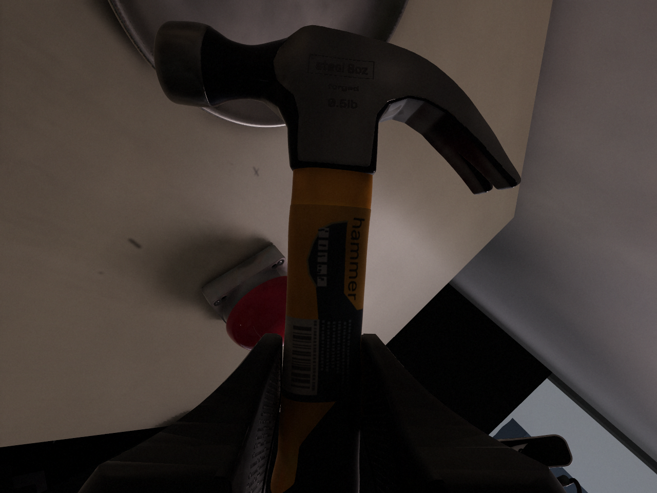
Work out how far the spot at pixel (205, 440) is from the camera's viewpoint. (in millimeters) The depth is 64 mm.
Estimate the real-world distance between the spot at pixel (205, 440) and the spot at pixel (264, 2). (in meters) About 0.233 m apart.
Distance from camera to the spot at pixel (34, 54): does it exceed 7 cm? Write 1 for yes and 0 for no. 1
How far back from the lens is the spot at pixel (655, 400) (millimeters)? 1181 mm or so.
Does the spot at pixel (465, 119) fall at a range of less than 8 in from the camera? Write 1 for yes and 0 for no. 1
